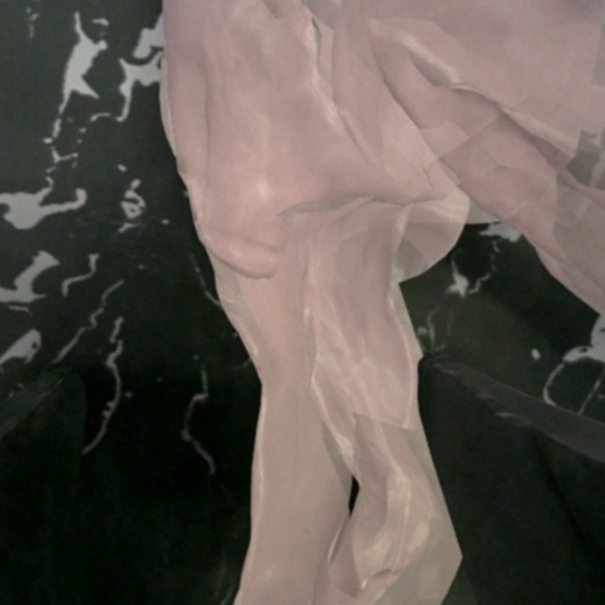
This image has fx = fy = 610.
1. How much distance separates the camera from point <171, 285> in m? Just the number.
0.156
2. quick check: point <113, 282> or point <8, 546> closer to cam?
point <8, 546>
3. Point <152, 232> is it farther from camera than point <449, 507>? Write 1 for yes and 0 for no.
1
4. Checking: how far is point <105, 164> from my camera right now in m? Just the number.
0.156
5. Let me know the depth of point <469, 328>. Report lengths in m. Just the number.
0.162
